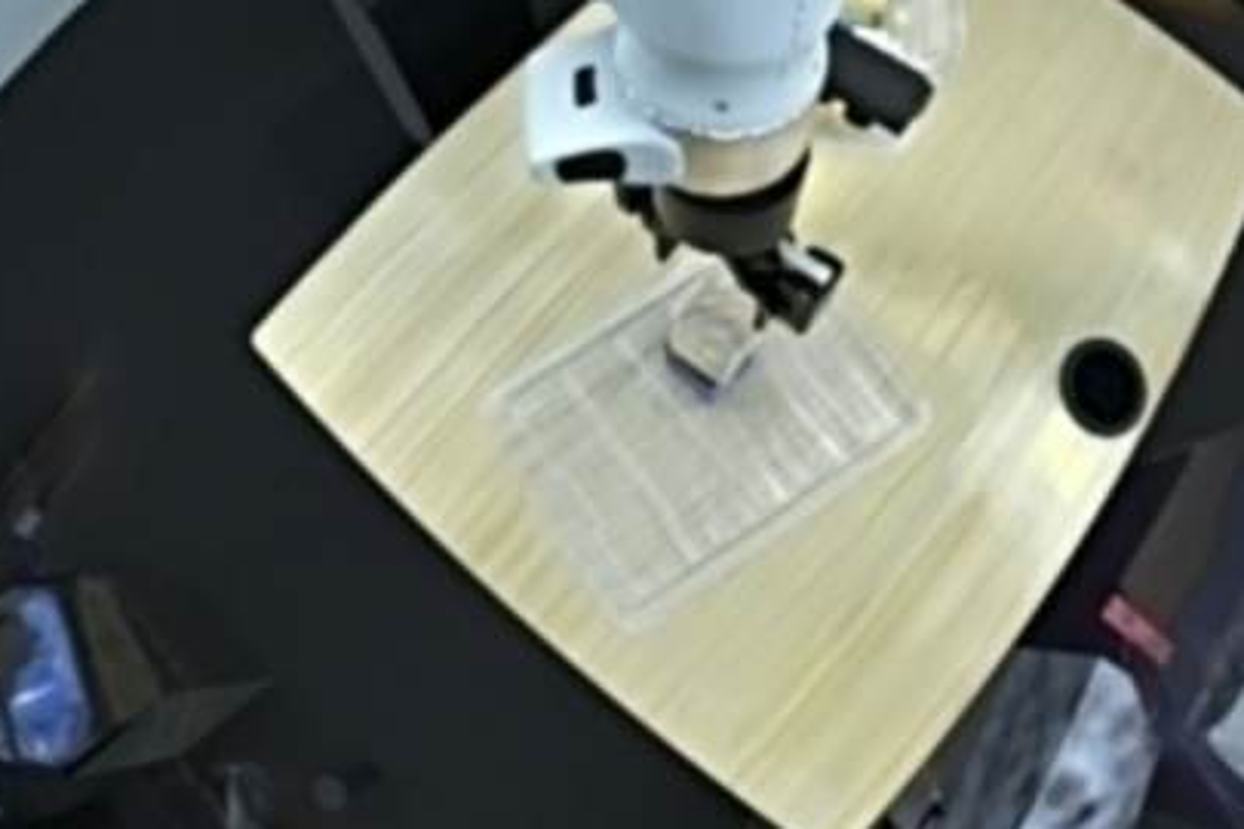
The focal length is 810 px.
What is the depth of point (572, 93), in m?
0.337
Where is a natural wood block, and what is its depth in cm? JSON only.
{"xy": [704, 336], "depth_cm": 55.7}
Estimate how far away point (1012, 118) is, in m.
0.731
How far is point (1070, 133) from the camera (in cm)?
72.5
